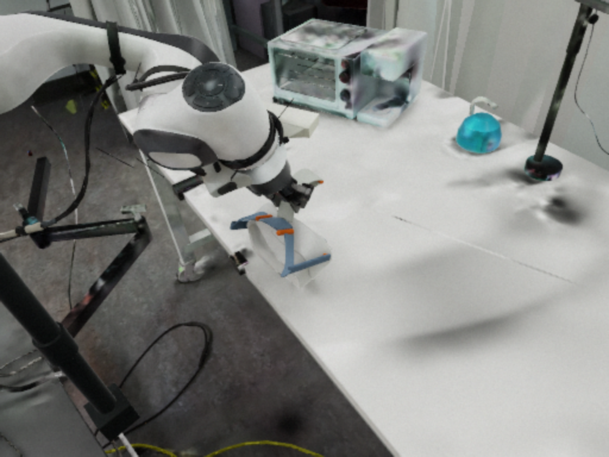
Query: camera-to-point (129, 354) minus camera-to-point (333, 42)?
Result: From the viewpoint, point (129, 354) is farther than point (333, 42) by approximately 1.3 ft.
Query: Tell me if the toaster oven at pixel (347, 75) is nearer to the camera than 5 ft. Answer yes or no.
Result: Yes.
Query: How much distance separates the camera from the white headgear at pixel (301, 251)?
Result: Along the camera's viewing axis, the white headgear at pixel (301, 251) is 2.5 ft out.
